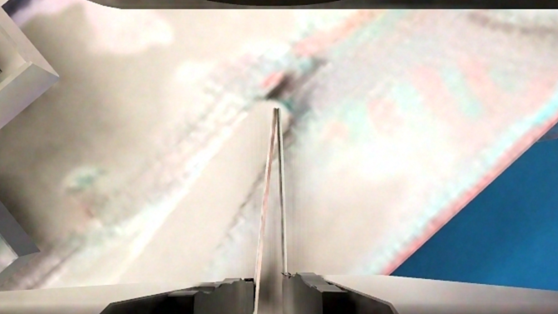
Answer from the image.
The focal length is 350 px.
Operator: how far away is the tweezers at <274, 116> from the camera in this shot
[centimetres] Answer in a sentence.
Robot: The estimated depth of the tweezers at <274, 116> from the camera is 9.4 cm.
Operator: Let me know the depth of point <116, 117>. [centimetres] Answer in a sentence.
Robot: From the lens, point <116, 117> is about 10.4 cm away.
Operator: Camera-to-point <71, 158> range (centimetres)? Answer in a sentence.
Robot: The distance between the camera and point <71, 158> comes out to 10.3 cm.
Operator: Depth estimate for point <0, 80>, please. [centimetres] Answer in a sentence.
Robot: Along the camera's viewing axis, point <0, 80> is 6.3 cm out.
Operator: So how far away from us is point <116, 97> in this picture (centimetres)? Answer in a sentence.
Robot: Relative to the camera, point <116, 97> sits at a depth of 10.5 cm.
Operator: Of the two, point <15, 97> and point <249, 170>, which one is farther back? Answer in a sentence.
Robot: Ranking point <15, 97> and point <249, 170> by depth, the farther comes out as point <249, 170>.
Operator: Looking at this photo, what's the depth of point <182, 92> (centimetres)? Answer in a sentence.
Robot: Point <182, 92> appears at a camera distance of 10.5 cm.
